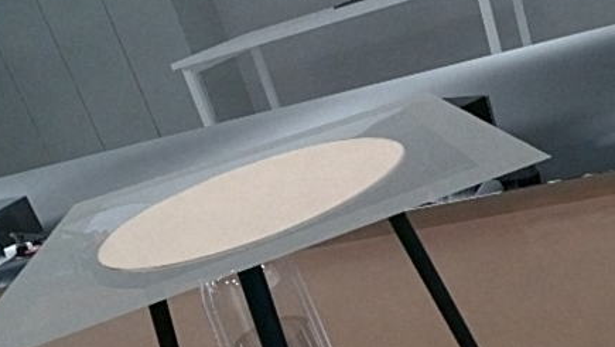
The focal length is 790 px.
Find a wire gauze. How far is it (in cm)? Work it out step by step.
Pixel: (176, 211)
Edges: (2, 294), (480, 119)
Apparent span = sqrt((480 - 2)**2 + (294 - 119)**2) = 509 px
Physical span ~ 12.8 cm
Distance = focal length * physical span / apparent span = 790 * 12.8 / 509 = 19.9 cm
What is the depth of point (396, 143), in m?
0.212
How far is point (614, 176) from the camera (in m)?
0.482
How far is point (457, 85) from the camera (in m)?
1.096
